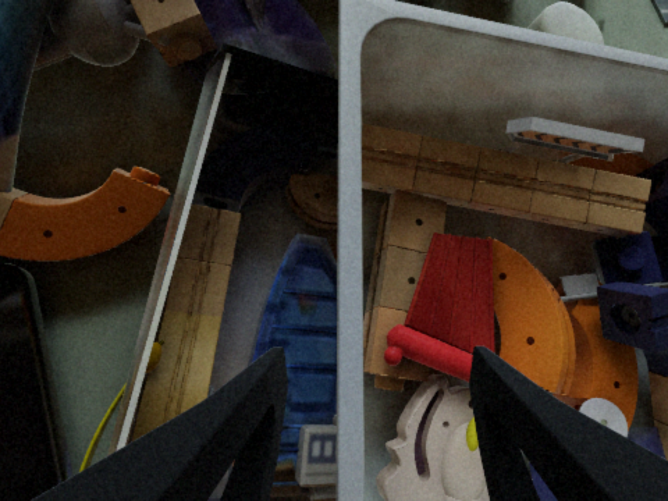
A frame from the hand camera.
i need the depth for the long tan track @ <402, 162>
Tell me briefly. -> Roughly 247 millimeters from the viewpoint.
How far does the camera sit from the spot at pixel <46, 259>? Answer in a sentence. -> The spot at pixel <46, 259> sits about 267 millimeters away.
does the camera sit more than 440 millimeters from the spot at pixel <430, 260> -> no
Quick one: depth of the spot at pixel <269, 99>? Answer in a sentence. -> It's roughly 297 millimeters from the lens.
